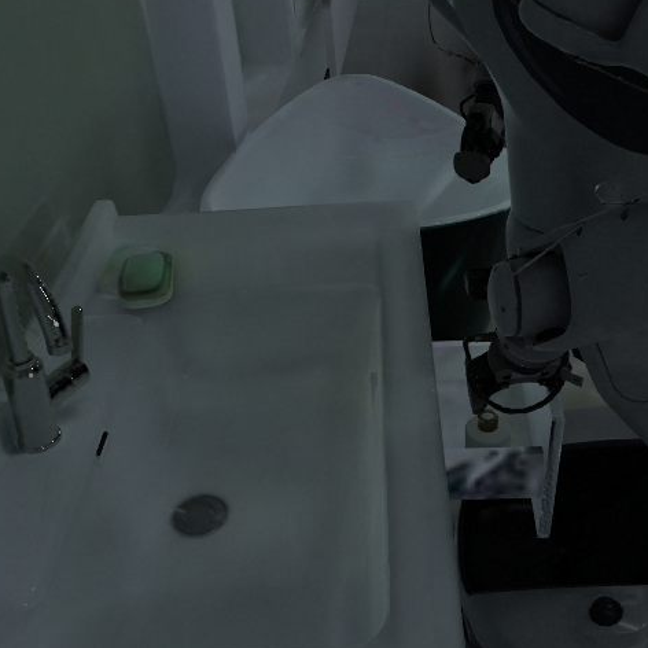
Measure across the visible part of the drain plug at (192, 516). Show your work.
Actual span ≈ 6.9 cm
Edge pixels: (171, 516), (227, 516)
Apparent span = 227 - 171 = 56 px
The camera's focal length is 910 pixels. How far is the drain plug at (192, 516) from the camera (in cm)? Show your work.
Distance = focal length · actual span / apparent span = 910 · 6.9 / 56 = 112.1 cm
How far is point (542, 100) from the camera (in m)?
0.994
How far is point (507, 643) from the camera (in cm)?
131.6
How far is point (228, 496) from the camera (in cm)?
113.9
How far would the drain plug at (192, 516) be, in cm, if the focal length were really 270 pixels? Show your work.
Distance = focal length · actual span / apparent span = 270 · 6.9 / 56 = 33.3 cm
